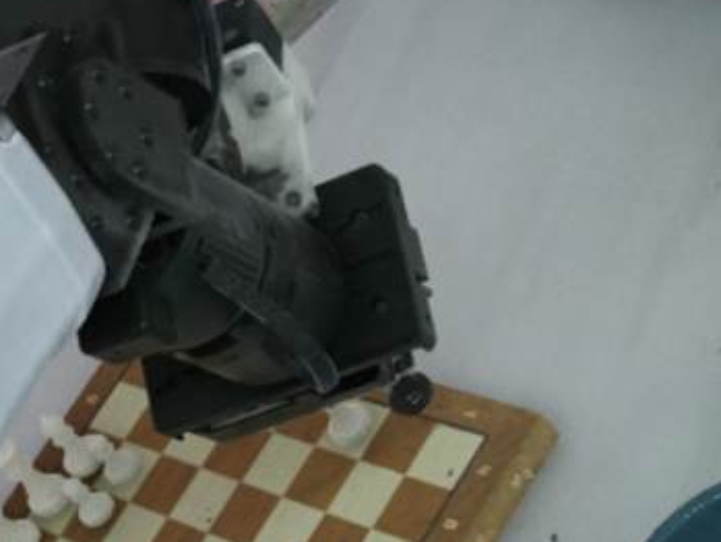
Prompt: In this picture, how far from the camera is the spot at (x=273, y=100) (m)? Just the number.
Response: 0.748

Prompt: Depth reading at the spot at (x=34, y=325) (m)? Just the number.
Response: 0.514

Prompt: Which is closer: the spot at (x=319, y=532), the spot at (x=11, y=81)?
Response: spot at (x=11, y=81)

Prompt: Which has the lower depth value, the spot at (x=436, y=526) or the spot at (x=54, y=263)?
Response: spot at (x=54, y=263)

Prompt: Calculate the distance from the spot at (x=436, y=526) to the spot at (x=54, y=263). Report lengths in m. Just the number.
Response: 0.331

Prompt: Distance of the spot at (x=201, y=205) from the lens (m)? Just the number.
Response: 0.593

